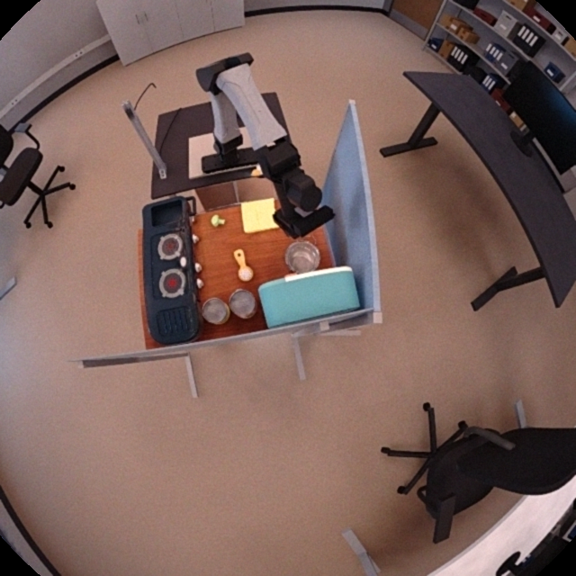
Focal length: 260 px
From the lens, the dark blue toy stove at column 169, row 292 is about 67.6 cm away.
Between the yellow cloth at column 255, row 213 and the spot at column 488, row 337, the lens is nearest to the yellow cloth at column 255, row 213.
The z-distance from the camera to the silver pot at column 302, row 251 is 76.4 cm.
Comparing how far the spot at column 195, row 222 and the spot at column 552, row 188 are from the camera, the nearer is the spot at column 195, row 222.
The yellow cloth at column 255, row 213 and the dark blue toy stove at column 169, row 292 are 34.3 cm apart.
